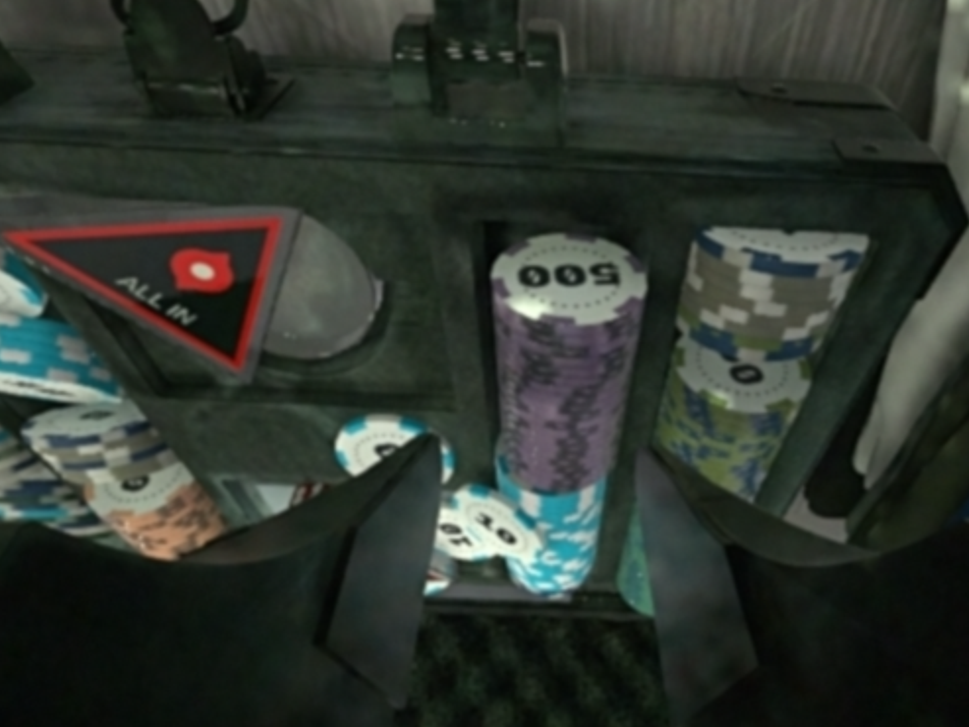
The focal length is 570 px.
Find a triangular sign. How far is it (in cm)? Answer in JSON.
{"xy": [201, 258], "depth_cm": 13.9}
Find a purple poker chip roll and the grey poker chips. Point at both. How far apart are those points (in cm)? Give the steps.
Purple poker chip roll: at (551, 419), depth ~ 15.5 cm
Grey poker chips: at (763, 299), depth ~ 12.4 cm
Difference in the image plane ~ 5.3 cm
Depth difference = 15.5 - 12.4 = 3.1 cm
Total distance = sqrt(difference in the image plane**2 + depth difference**2) = sqrt(5.3**2 + 3.1**2) = 6.1 cm
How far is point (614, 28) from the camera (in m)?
0.14
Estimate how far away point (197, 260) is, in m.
0.14
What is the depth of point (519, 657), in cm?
27.6
